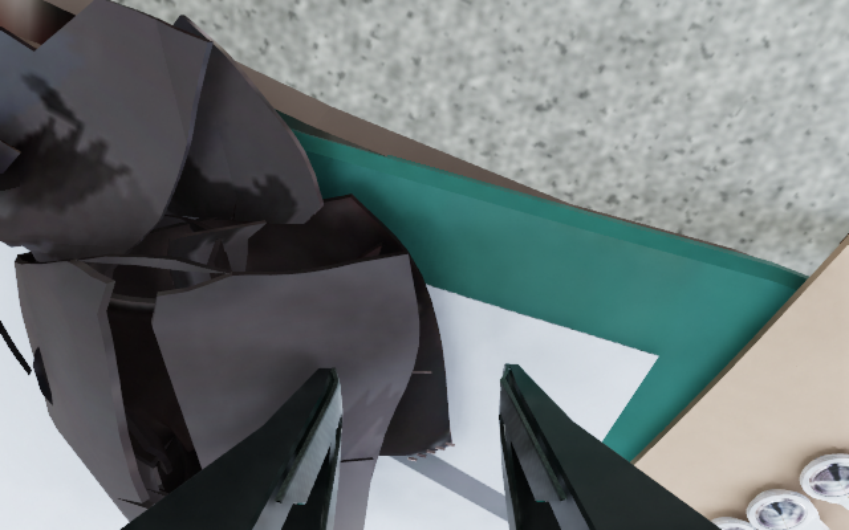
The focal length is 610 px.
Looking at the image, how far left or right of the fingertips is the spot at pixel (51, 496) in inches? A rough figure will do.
6 inches to the left.

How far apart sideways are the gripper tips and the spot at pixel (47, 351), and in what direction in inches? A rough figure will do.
4 inches to the left.

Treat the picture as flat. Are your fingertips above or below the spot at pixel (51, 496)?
Above.

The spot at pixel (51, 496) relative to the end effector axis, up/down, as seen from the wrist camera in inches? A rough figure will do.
5 inches down.

